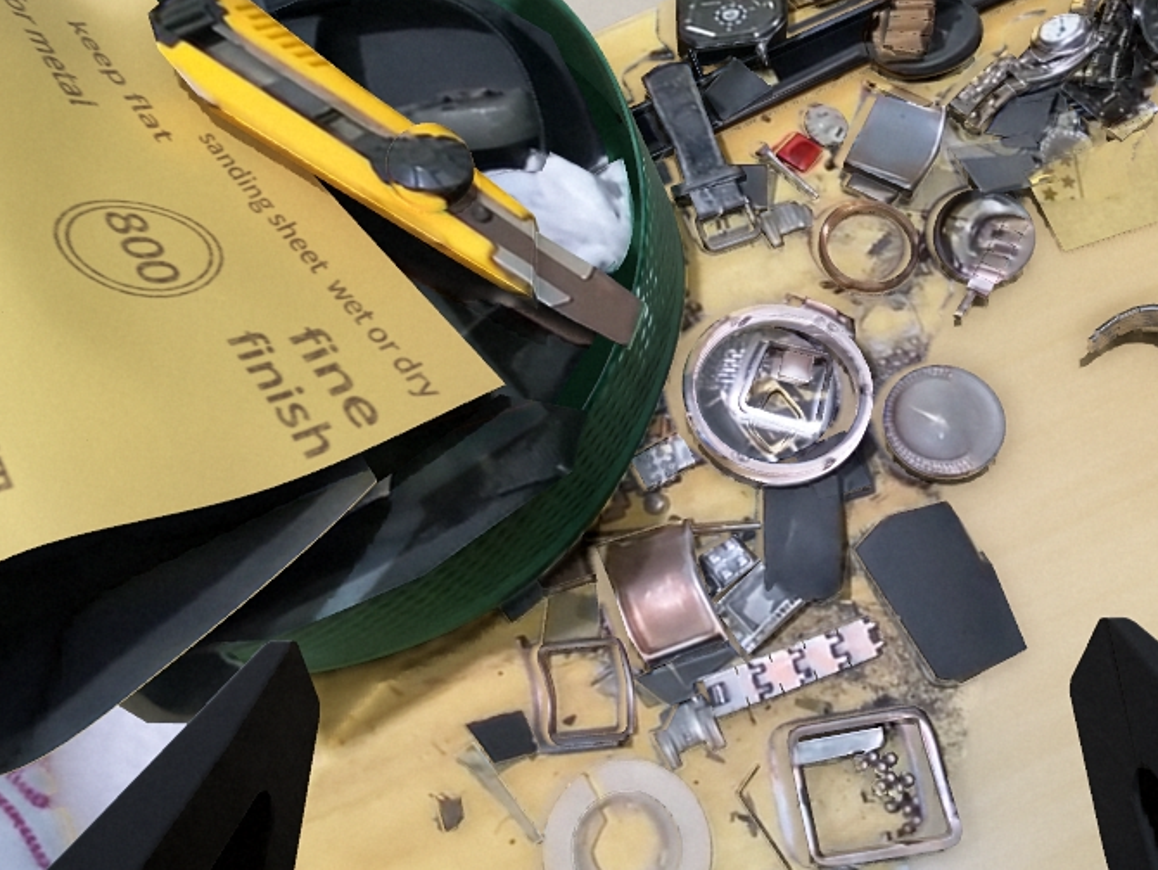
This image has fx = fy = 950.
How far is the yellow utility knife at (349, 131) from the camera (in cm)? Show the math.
Actual span ≈ 18.6 cm
Endpoints: (155, 5), (641, 321)
Span in pixels = sqrt((641 - 155)^2 + (321 - 5)^2) = 580 px
Depth = focal length * actual span / span in pixels = 950 * 18.6 / 580 = 30.5 cm
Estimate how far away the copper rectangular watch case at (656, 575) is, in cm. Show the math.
Actual span ≈ 4.2 cm
Endpoints: (642, 531), (684, 656)
Span in pixels = sqrt((684 - 642)^2 + (656 - 531)^2) = 132 px
Depth = focal length * actual span / span in pixels = 950 * 4.2 / 132 = 30.2 cm
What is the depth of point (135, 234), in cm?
26.3
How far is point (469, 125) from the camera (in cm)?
32.8
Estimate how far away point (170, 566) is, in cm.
22.8
